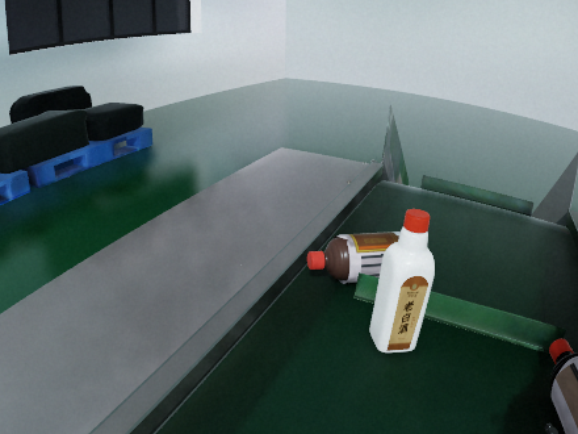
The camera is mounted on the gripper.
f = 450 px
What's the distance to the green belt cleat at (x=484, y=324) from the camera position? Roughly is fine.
~23 inches
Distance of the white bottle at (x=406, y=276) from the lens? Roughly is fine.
~20 inches
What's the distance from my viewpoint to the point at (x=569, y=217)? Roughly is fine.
~40 inches
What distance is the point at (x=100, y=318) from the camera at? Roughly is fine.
~22 inches
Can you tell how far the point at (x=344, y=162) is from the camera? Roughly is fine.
~49 inches
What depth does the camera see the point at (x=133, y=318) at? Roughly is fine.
~22 inches
